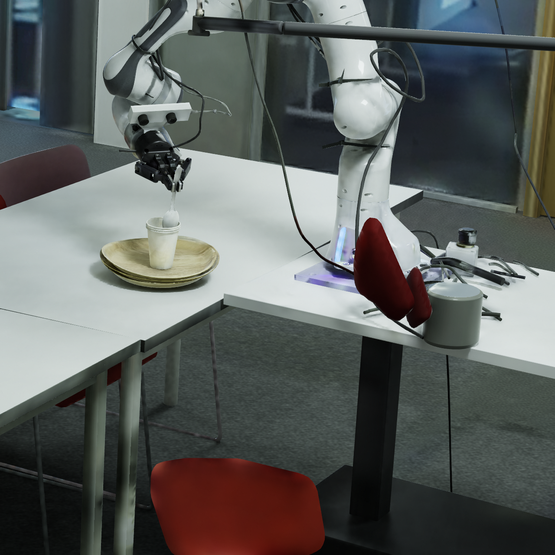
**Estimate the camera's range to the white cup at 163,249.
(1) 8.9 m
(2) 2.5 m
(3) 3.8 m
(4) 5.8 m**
3

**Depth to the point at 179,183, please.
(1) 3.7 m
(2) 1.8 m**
1

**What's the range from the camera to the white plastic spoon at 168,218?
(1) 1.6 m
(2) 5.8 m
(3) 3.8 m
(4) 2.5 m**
3

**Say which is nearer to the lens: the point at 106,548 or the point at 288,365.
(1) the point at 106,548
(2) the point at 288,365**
1

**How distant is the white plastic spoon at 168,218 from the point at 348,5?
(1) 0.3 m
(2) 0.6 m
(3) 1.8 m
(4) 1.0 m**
2

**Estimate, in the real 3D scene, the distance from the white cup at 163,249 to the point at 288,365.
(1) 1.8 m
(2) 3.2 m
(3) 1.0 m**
1

